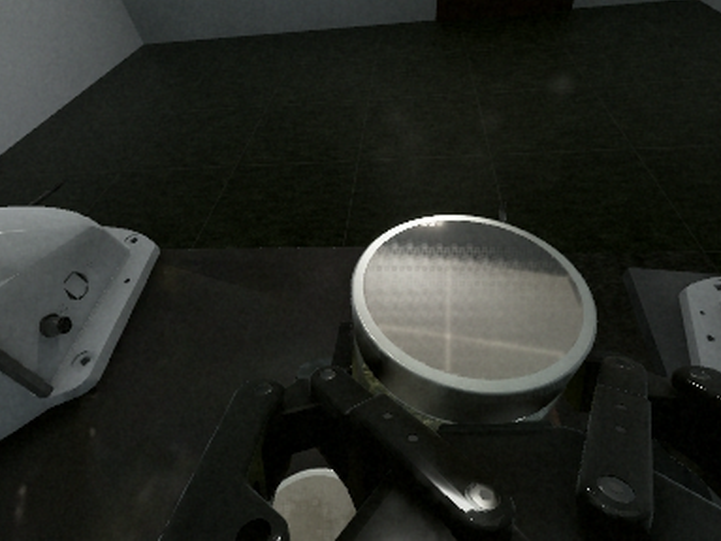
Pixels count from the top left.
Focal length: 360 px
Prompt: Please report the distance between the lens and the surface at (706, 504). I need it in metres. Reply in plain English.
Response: It's 0.066 meters away.

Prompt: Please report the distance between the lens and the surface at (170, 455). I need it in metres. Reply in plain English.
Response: It's 0.251 meters away.

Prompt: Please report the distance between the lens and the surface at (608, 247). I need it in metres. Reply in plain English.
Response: It's 1.166 meters away.

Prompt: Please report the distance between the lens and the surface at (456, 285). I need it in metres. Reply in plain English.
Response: It's 0.116 meters away.

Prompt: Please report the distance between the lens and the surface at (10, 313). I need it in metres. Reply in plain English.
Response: It's 0.254 meters away.

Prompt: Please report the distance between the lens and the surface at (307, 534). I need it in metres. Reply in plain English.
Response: It's 0.197 meters away.

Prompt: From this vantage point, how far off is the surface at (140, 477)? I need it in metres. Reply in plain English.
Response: That's 0.244 meters.

